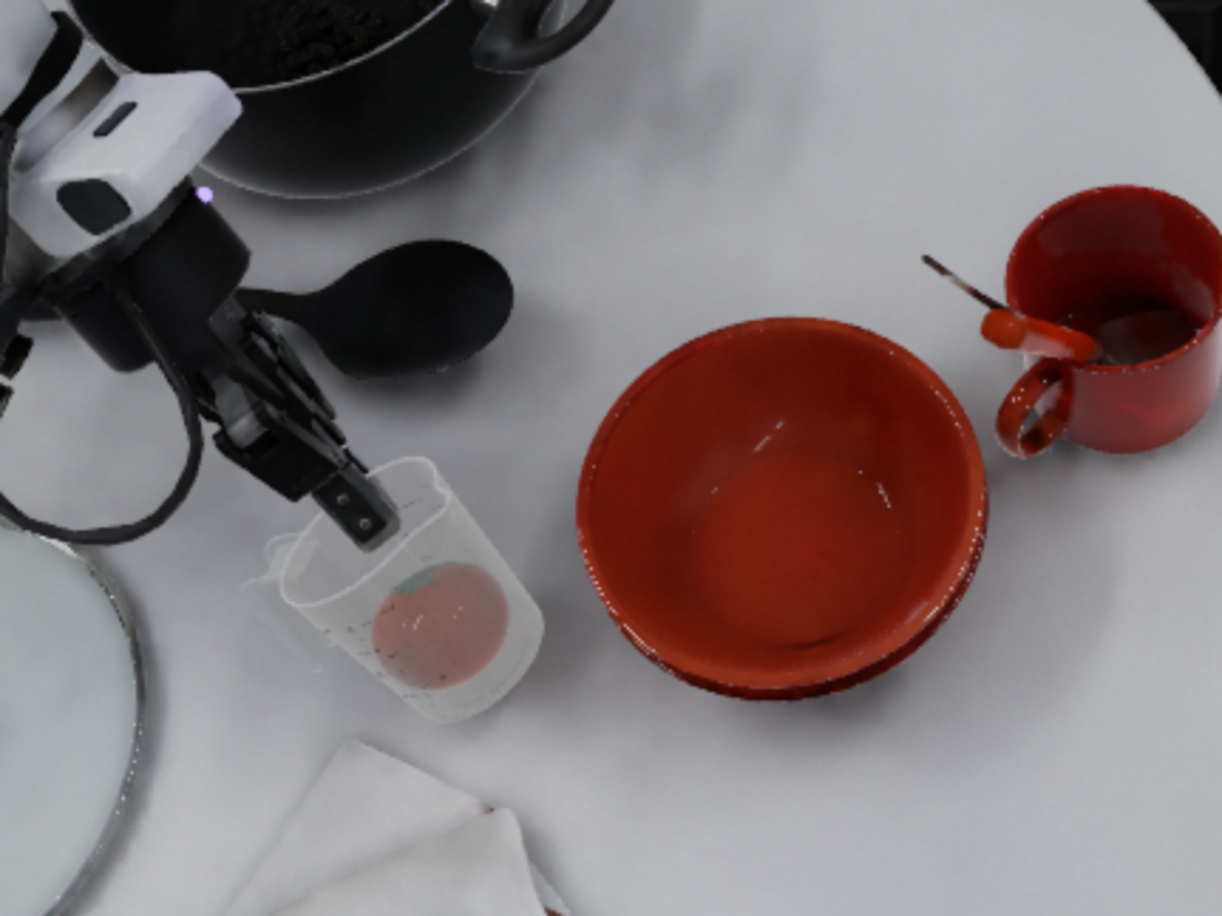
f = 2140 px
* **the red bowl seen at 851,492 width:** 162 mm
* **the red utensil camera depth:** 755 mm
